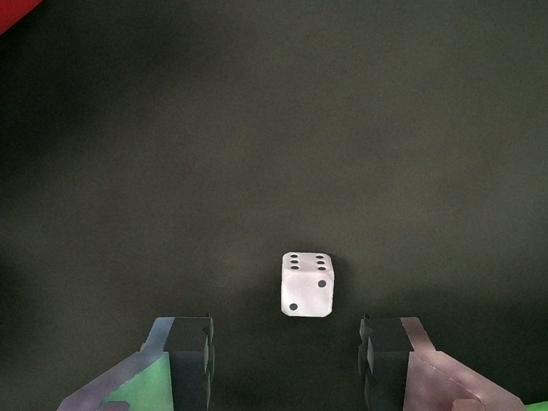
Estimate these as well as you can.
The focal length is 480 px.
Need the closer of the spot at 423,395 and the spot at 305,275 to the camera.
The spot at 423,395.
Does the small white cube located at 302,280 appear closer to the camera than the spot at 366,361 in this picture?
No.
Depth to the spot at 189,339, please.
Roughly 0.115 m.
